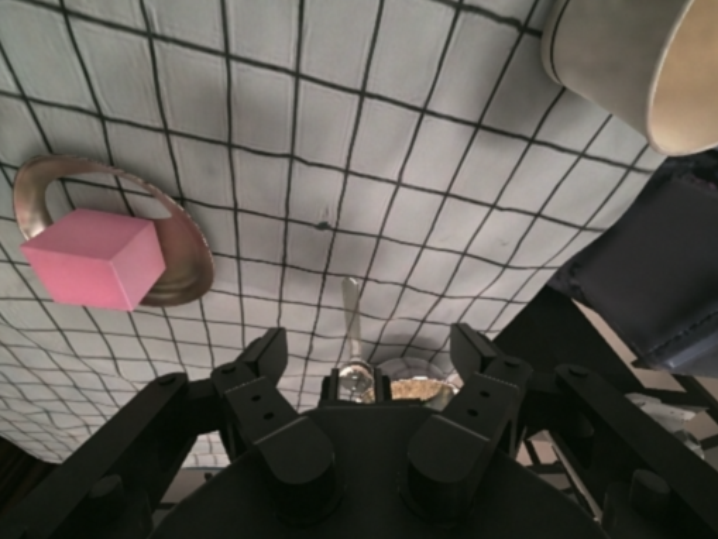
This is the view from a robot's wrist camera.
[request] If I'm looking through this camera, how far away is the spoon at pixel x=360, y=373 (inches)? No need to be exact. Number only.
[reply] 9
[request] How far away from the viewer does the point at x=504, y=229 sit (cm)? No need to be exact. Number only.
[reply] 22
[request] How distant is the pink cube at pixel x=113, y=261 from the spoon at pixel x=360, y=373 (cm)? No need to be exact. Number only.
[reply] 20
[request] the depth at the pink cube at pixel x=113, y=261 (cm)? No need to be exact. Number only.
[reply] 18
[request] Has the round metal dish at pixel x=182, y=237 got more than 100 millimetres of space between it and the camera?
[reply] Yes.
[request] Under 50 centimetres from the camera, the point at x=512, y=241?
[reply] Yes.
